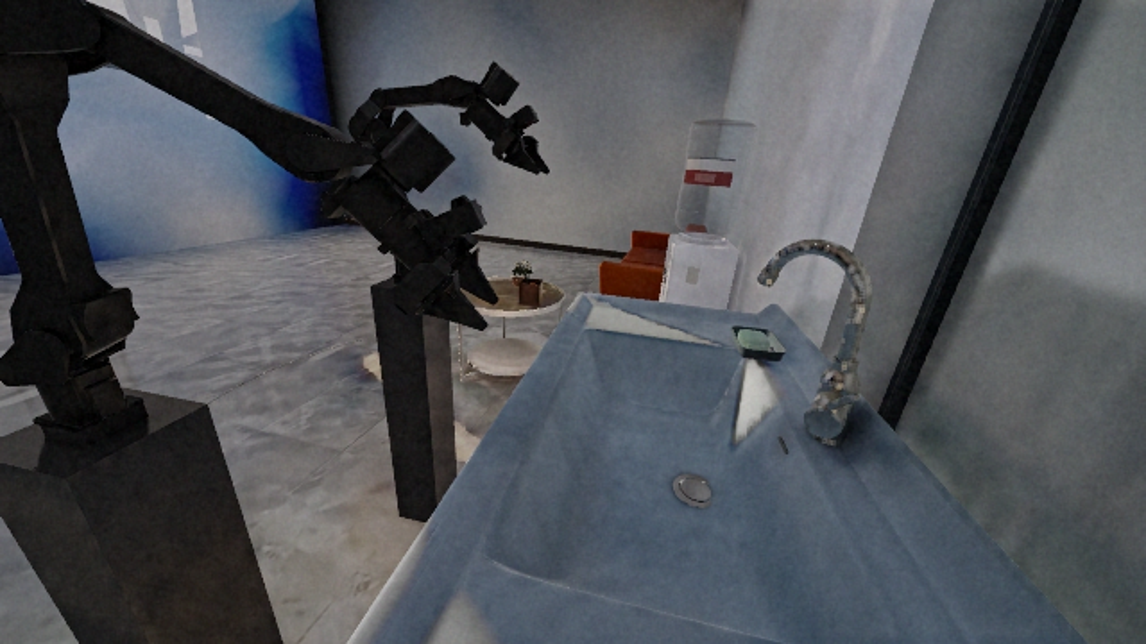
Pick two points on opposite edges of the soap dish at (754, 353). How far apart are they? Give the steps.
True size ≈ 10.2 cm
Edges: (734, 341), (785, 347)
Apparent size = √((785 − 734)² + (347 − 341)²) = 51 px
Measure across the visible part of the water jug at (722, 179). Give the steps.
True size ≈ 24.9 cm
Edges: (684, 171), (744, 184)
Apparent size = √((744 − 684)² + (184 − 171)²) = 61 px
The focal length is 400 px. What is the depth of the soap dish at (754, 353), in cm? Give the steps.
Depth = focal length × true size ÷ apparent size = 400 × 10.2 ÷ 51 = 80.0 cm
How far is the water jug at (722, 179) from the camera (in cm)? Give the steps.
Depth = focal length × true size ÷ apparent size = 400 × 24.9 ÷ 61 = 163.3 cm
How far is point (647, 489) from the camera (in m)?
0.635
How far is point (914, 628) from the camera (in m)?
0.327
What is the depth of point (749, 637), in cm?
31.4
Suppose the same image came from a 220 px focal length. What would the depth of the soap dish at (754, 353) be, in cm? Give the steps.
Depth = focal length × true size ÷ apparent size = 220 × 10.2 ÷ 51 = 44.0 cm
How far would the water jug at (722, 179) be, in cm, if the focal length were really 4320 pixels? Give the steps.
Depth = focal length × true size ÷ apparent size = 4320 × 24.9 ÷ 61 = 1763.4 cm
